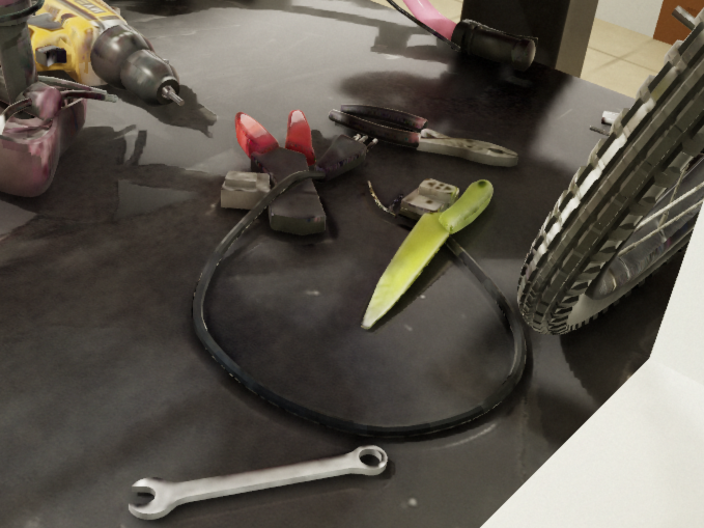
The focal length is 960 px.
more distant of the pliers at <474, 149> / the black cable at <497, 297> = The pliers.
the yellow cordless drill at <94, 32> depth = 854 mm.
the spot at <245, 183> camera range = 728 mm.
